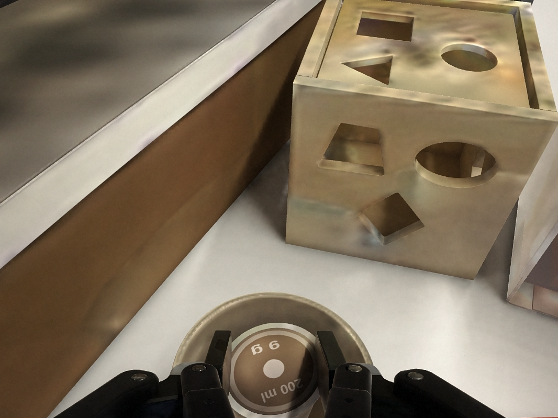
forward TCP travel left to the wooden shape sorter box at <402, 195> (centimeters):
10.8
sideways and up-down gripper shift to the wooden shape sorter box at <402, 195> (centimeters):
right: 8.5, up: 6.0
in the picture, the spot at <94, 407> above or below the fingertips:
below
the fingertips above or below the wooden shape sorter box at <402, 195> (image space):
below
